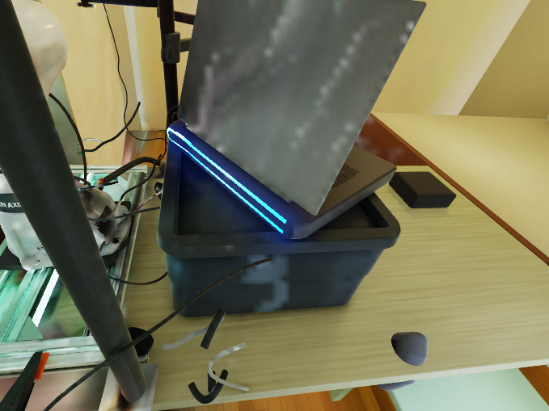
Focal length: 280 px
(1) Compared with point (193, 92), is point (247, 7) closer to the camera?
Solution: yes
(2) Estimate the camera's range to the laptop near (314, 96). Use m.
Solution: 0.339m
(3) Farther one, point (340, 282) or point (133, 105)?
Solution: point (133, 105)
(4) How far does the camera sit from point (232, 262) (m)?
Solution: 0.389m
